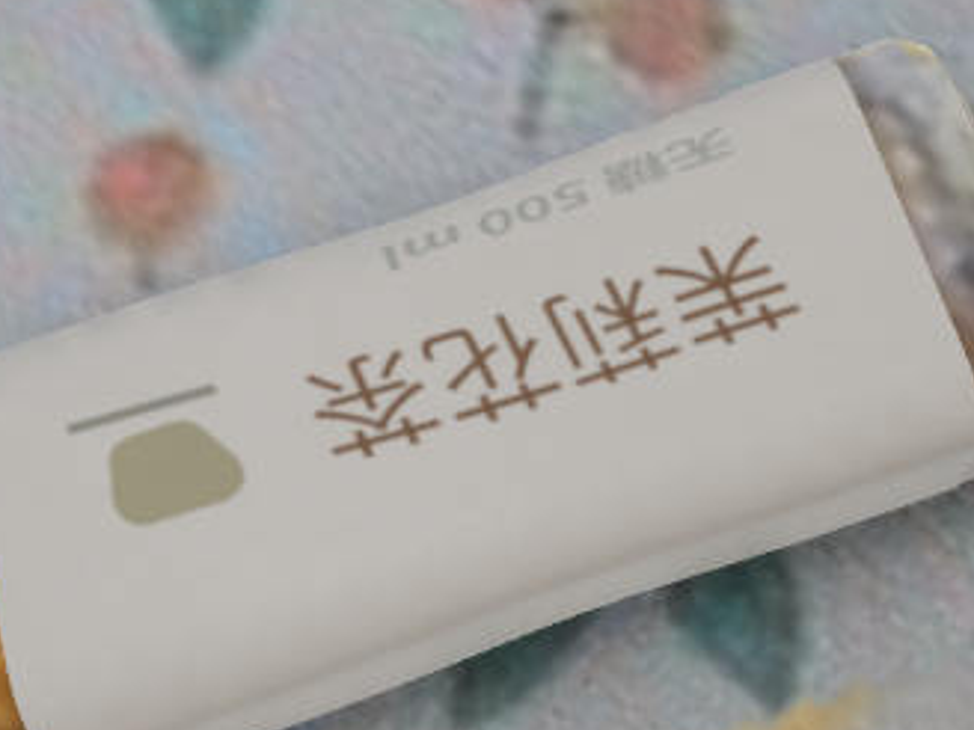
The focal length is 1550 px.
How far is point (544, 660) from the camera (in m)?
0.24
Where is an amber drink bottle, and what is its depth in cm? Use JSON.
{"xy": [99, 565], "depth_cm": 19.3}
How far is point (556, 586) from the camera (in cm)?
19.7
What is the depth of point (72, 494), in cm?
19.6
